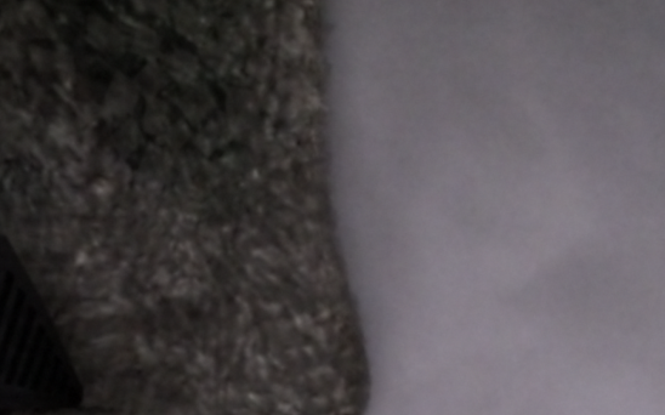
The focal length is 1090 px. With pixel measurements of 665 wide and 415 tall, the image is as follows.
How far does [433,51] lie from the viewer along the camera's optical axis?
0.235 meters

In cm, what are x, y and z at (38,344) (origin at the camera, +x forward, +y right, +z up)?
(18.9, -4.9, -2.3)

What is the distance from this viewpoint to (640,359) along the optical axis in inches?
8.96

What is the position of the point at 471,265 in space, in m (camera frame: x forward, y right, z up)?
(0.232, 0.030, -0.012)

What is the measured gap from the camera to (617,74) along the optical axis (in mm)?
230

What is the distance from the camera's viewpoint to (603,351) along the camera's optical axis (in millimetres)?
228

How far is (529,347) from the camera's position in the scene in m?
0.230

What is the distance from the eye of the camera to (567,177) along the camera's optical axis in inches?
9.08

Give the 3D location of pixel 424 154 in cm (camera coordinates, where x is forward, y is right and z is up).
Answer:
(23.4, 2.0, 1.1)

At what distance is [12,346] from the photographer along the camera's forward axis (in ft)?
0.588

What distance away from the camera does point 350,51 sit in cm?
23.6

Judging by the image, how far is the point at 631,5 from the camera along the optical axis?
0.230m
